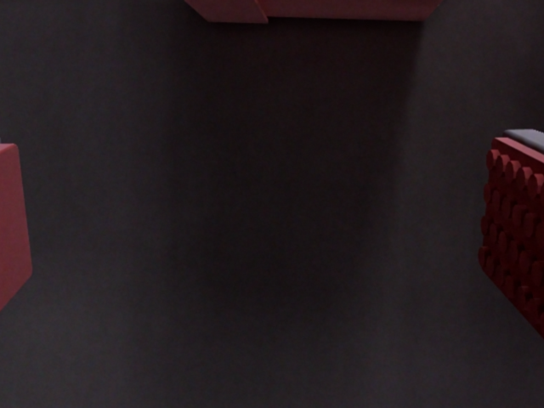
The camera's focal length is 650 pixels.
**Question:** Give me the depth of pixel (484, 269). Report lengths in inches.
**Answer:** 4.1 inches.

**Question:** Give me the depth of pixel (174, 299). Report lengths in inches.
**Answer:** 14.4 inches.

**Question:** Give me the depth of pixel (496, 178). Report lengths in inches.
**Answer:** 3.8 inches.

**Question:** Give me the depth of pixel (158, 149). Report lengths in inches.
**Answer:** 14.1 inches.

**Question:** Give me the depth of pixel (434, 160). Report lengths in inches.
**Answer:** 13.4 inches.

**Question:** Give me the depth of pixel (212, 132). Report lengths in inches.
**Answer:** 13.9 inches.

